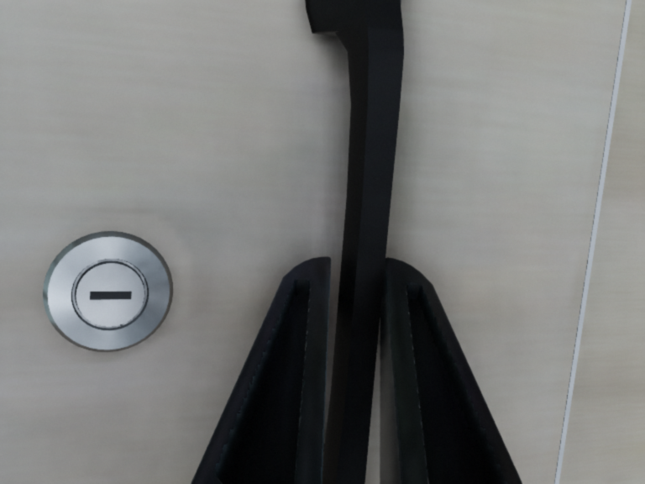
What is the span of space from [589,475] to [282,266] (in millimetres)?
333

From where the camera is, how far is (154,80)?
0.380 ft

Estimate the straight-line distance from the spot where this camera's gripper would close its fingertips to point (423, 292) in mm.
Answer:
13

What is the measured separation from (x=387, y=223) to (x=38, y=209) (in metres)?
0.06

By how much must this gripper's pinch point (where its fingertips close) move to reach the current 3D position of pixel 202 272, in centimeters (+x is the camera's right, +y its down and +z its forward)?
(-2.9, -0.3, 0.7)

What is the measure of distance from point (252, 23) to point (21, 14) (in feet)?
0.12

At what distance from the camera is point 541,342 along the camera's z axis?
158mm

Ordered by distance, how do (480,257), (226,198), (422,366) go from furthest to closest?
(480,257) > (226,198) > (422,366)

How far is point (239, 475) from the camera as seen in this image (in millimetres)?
78

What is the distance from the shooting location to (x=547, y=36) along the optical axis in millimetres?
142

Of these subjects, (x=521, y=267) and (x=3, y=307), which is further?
(x=521, y=267)

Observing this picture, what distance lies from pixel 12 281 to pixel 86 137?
0.091ft

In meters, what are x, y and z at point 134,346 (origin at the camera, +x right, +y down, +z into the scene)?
(-0.035, 0.019, 0.123)

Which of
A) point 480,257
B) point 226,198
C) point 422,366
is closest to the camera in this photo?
point 422,366

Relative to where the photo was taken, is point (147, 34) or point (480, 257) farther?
point (480, 257)

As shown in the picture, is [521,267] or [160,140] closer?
[160,140]

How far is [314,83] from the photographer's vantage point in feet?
0.41

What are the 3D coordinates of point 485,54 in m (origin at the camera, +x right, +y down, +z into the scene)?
(0.034, -0.039, 0.138)

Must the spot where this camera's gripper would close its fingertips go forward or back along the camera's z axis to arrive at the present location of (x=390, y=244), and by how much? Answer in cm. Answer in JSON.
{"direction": "forward", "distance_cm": 2.0}

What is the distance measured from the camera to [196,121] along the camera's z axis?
0.392 ft

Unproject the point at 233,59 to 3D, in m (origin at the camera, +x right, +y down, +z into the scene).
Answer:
(-0.016, -0.033, 0.120)

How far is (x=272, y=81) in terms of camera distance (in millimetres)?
123

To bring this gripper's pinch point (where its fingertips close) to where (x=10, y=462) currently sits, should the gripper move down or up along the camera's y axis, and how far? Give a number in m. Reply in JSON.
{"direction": "down", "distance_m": 0.031}

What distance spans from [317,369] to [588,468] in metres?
0.35

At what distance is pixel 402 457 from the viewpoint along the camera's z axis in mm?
78

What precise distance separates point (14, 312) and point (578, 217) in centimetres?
12.1

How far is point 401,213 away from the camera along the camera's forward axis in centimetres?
13.8
